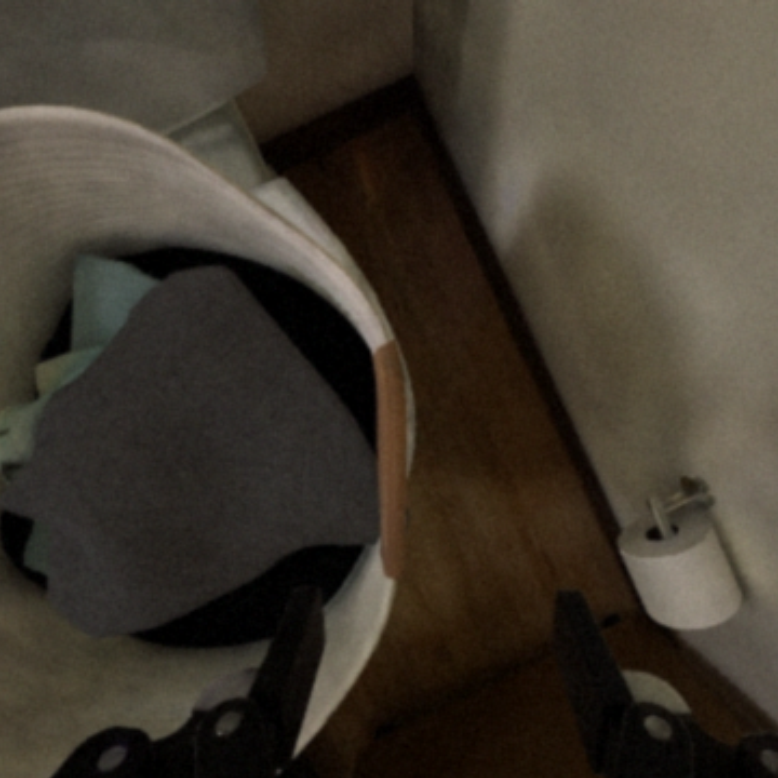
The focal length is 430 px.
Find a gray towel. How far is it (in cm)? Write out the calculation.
Location: (171, 519)
Endpoints: (112, 341), (241, 583)
Span in pixels = √((241 - 112)² + (583 - 341)²) = 274 px
Physical span ≈ 19.2 cm
Depth = focal length × physical span / span in pixels = 430 × 19.2 / 274 = 30.1 cm
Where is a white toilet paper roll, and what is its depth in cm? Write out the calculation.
Location: (660, 573)
Endpoints: (637, 589), (723, 552)
Span in pixels = √((723 - 637)² + (589 - 552)²) = 94 px
Physical span ≈ 11.3 cm
Depth = focal length × physical span / span in pixels = 430 × 11.3 / 94 = 51.7 cm
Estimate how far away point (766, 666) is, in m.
0.613
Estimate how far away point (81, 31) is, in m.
0.403
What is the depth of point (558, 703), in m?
0.843
